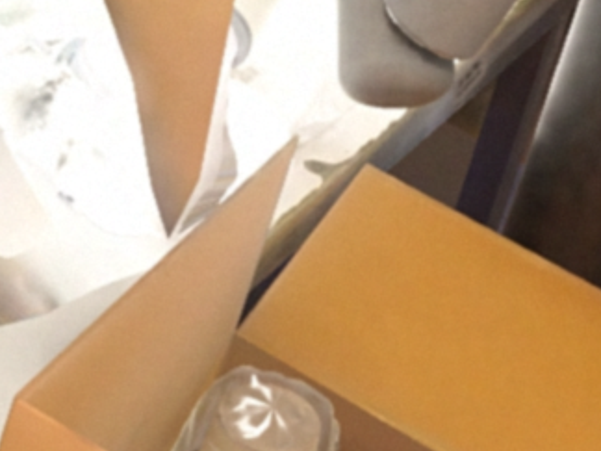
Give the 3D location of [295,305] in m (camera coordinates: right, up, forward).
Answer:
(-0.004, -0.062, 3.441)

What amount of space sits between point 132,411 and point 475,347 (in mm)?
305

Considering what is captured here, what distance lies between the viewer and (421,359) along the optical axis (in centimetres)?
342.0

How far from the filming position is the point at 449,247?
3483mm

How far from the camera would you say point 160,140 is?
3.12 m

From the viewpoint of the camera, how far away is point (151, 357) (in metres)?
3.25

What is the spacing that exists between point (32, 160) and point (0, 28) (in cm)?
26.4

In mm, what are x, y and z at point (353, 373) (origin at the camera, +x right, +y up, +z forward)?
(41, -115, 3408)

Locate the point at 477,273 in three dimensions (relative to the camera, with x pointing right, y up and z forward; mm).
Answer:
(140, -38, 3470)

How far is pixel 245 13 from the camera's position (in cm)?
360.2

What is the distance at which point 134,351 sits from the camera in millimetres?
3198

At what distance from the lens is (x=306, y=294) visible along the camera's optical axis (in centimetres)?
344.8

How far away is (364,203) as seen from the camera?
350.2 centimetres

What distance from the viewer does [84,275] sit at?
326.3cm
